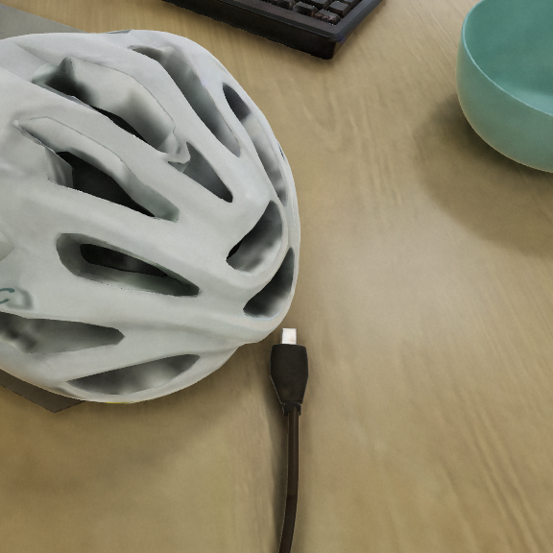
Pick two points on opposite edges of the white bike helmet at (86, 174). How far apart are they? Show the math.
Physical size ~ 18.4 cm
Edge pixels: (69, 32), (115, 403)
Apparent size = sqrt((115 - 69)**2 + (403 - 32)**2) = 374 px
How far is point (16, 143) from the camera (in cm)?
22.9
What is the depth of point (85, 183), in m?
0.253
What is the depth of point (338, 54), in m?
0.480
